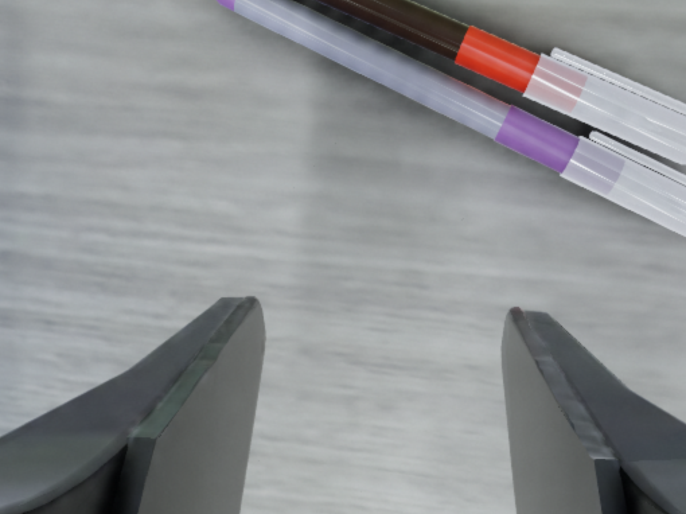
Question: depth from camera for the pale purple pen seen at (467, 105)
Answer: 21.9 cm.

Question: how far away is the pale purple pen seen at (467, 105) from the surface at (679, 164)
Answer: 5.4 cm.

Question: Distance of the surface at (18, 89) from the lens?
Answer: 24.6 cm.

